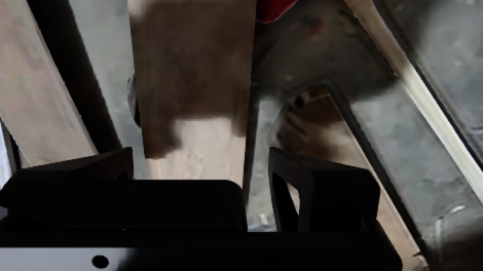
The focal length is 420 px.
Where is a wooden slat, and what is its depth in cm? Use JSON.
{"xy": [202, 73], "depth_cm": 17.2}
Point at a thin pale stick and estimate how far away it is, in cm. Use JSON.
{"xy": [421, 95], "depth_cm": 21.5}
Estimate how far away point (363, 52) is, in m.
0.203
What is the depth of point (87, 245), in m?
0.097
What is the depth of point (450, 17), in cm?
19.7
